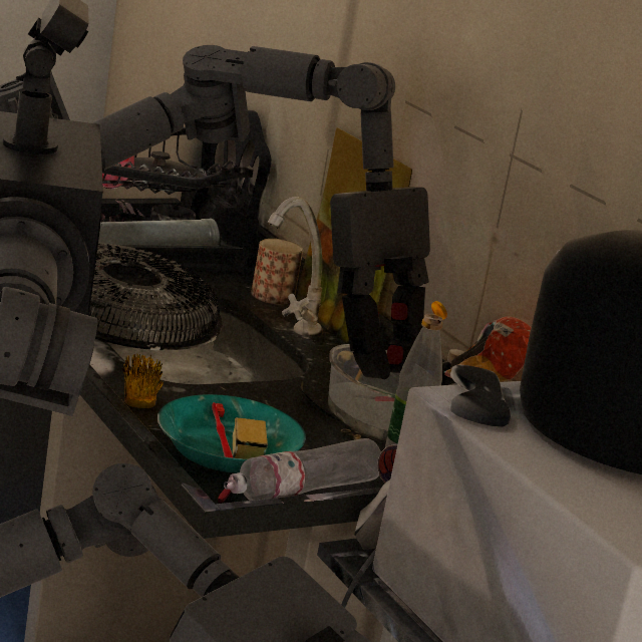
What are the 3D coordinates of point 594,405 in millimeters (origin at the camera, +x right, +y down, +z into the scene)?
(328, 102, 1845)

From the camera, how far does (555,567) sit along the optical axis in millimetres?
1761

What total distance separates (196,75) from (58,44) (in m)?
0.612

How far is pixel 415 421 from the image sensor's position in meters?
2.001

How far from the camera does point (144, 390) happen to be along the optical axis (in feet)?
7.725

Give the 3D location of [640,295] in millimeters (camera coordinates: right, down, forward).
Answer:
(374, -30, 1802)

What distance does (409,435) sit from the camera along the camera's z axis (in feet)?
6.608

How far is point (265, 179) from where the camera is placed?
304.9 cm

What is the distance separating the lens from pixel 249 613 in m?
1.539

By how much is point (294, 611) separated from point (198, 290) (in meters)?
1.260

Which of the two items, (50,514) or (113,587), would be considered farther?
(113,587)

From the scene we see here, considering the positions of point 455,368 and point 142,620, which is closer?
point 455,368

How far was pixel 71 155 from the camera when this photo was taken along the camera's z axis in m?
1.915

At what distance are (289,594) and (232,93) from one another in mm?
1081

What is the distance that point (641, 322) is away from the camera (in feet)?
5.888

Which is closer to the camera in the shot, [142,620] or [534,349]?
[534,349]

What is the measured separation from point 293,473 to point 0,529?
595 millimetres
